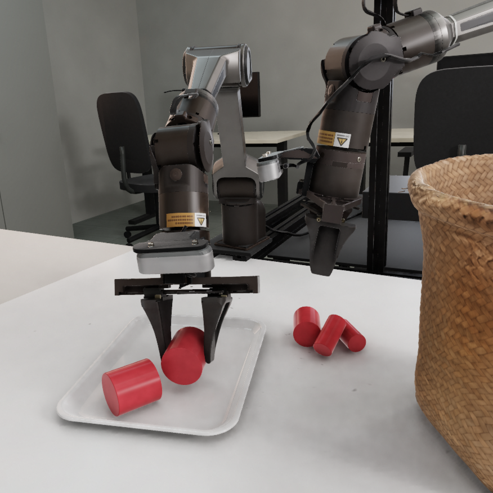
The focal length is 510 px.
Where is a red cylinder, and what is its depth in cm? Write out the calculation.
Position in the image: (306, 318)
Edge pixels: (293, 326), (320, 326)
Size in pixels = 320 - 293 = 27 px
Physical size: about 3.4 cm
Depth = focal length * physical size / size in pixels = 510 * 3.4 / 27 = 64.2 cm
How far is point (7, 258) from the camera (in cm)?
112.8
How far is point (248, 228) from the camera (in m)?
1.011
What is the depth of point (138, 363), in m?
0.542
